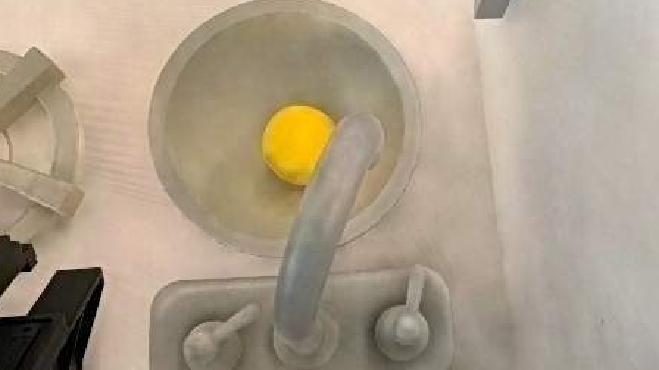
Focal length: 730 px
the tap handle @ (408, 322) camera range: 13.6in.
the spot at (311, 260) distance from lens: 10.1in.
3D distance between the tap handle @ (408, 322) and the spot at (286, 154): 5.5in.
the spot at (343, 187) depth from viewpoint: 10.1in.
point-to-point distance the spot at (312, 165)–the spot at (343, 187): 7.1in.
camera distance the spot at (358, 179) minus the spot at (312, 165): -6.9in.
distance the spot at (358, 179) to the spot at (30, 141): 9.6in.
